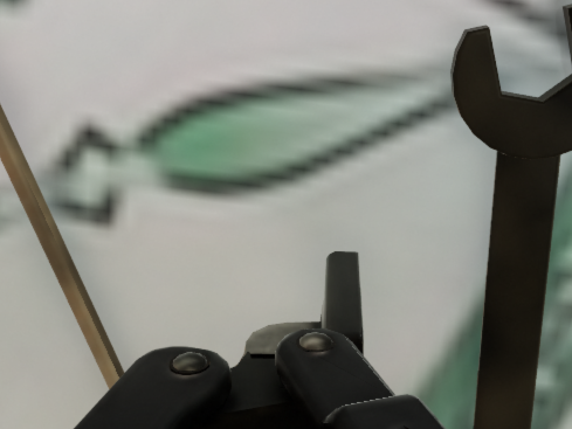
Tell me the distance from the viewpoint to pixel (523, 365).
18.2 cm
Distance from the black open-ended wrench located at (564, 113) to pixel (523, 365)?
5.7 cm
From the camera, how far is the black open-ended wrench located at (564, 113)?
16.2 cm
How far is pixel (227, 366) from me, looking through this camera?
11.7 cm
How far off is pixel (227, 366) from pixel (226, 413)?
0.7 cm
